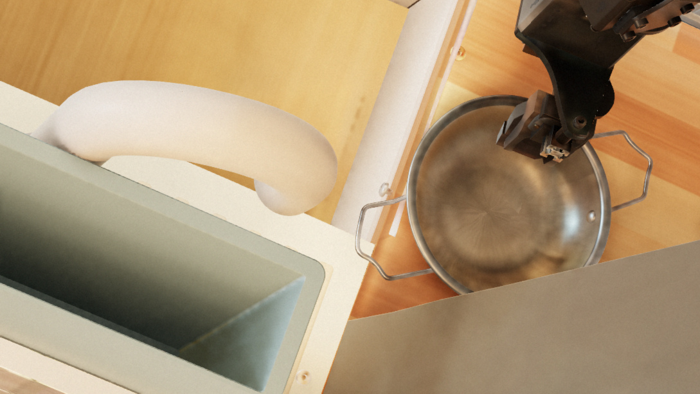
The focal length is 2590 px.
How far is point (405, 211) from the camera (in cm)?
115.4
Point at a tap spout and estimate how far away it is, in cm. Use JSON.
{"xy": [179, 116], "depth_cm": 89.7}
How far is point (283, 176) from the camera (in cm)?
91.5
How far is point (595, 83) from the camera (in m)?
1.092
